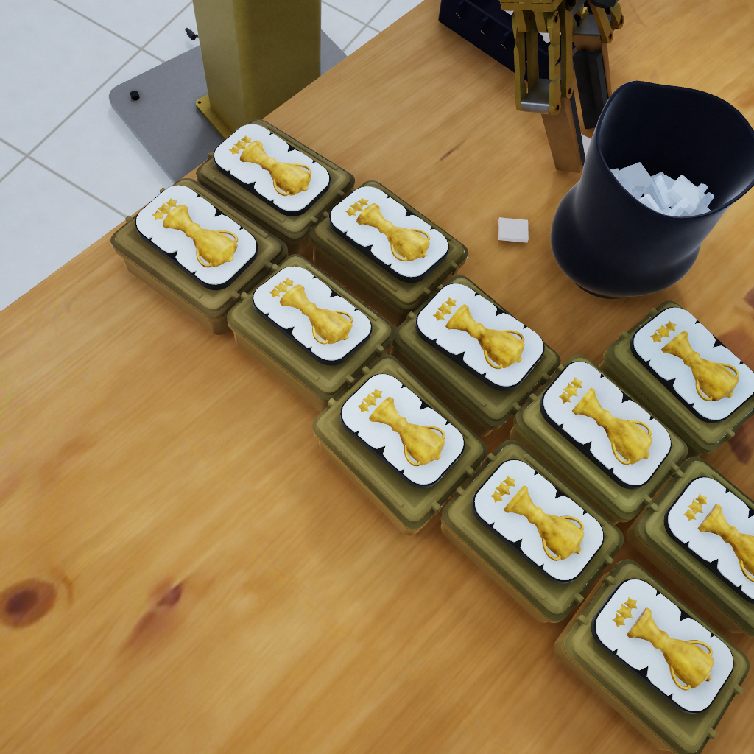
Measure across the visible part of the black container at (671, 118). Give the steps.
True size ≈ 14.7 cm
Edge pixels: (608, 298), (704, 91)
Size in pixels = √((704 - 608)² + (298 - 91)²) = 228 px
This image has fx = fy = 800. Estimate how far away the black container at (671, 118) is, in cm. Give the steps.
Depth = focal length · true size / size in pixels = 800 · 14.7 / 228 = 51.6 cm
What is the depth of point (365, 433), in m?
0.489
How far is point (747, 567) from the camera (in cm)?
47.4
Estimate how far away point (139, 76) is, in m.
1.555
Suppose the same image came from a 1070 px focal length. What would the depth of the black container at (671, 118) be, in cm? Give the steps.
Depth = focal length · true size / size in pixels = 1070 · 14.7 / 228 = 69.0 cm
